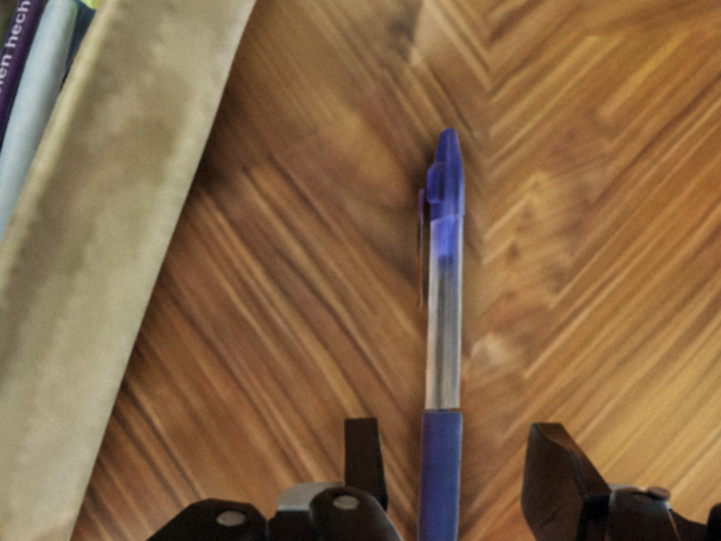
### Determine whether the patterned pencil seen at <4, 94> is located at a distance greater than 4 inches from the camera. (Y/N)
Y

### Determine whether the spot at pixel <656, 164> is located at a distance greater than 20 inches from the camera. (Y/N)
N

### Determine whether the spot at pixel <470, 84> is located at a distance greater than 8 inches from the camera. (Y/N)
Y

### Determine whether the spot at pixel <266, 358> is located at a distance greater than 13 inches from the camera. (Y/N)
N

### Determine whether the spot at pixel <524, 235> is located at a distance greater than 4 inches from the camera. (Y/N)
Y

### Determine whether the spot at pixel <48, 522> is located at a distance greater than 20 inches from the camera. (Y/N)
N

